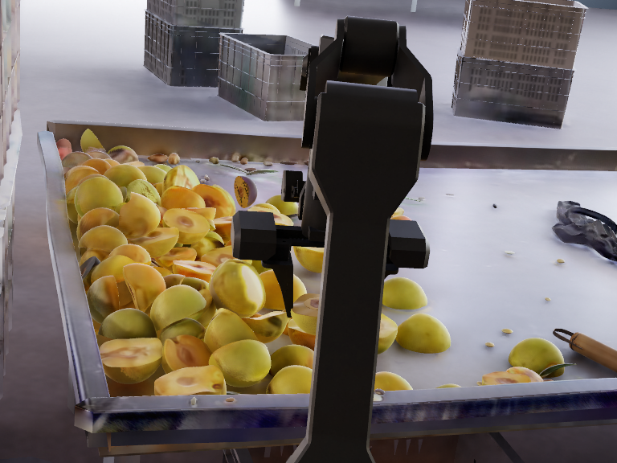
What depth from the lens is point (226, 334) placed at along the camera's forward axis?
3.437 ft

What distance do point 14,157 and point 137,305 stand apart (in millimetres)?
310

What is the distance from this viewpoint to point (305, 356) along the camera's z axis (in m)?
1.078

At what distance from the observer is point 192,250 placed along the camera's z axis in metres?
1.331

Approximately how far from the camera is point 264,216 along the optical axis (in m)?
0.965

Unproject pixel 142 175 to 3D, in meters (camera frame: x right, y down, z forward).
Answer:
(-0.255, -0.086, 1.553)

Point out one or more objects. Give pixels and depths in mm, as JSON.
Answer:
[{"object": "fruit", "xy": [227, 281], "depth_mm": 1128}, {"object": "dark crumpled scrap", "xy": [591, 231], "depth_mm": 1622}]

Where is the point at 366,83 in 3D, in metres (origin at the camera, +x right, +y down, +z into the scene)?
(0.048, -0.121, 0.826)

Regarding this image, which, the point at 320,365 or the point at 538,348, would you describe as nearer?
the point at 320,365

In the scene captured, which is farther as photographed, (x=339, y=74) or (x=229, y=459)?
(x=229, y=459)

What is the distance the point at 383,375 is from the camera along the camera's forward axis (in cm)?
103.4

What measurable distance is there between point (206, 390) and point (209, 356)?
0.111 m

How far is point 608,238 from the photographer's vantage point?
1623 millimetres

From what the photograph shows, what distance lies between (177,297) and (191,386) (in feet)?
0.514

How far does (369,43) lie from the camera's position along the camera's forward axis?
702 mm

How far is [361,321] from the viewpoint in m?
0.639

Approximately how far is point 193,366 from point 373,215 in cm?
44.4

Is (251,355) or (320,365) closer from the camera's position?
(320,365)
